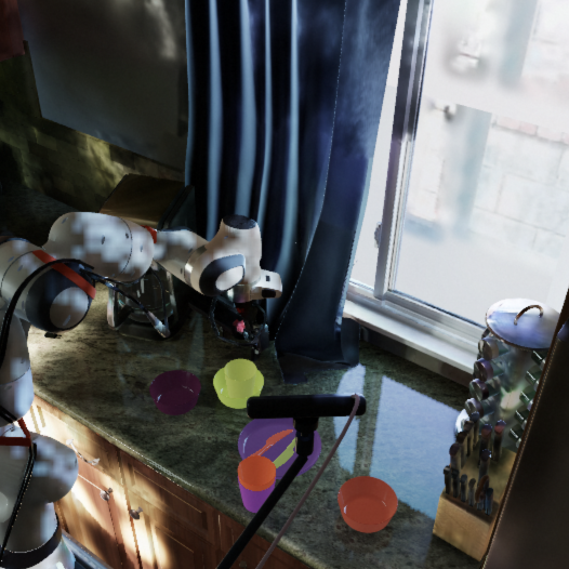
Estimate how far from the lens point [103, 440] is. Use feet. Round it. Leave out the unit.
6
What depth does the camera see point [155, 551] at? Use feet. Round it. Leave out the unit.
6
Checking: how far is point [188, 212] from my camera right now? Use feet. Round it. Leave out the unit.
6
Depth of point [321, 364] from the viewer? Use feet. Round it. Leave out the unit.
6
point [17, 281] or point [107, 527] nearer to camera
point [17, 281]
